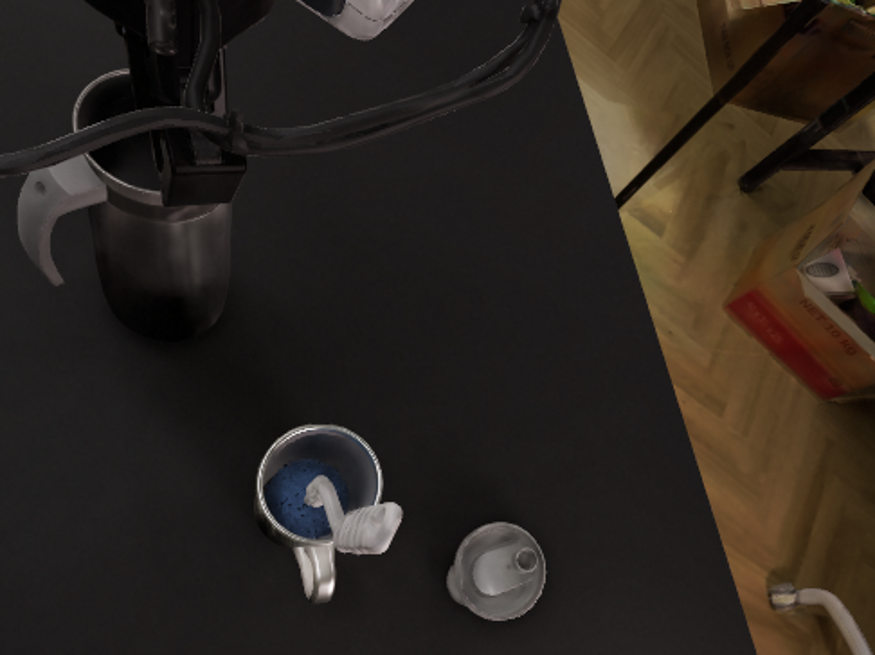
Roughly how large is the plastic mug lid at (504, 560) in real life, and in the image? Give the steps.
Physical size ≈ 8.8 cm
Opposite edges: (477, 615), (521, 527)
Apparent size = sqrt((521 - 477)^2 + (615 - 527)^2) = 98 px
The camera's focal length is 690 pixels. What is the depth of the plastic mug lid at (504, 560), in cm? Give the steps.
Distance = focal length * physical size / apparent size = 690 * 8.8 / 98 = 62.0 cm
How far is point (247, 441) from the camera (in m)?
0.58
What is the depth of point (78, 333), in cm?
55.3
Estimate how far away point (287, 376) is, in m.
0.61
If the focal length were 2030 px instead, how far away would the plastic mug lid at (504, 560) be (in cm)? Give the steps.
Distance = focal length * physical size / apparent size = 2030 * 8.8 / 98 = 182.3 cm
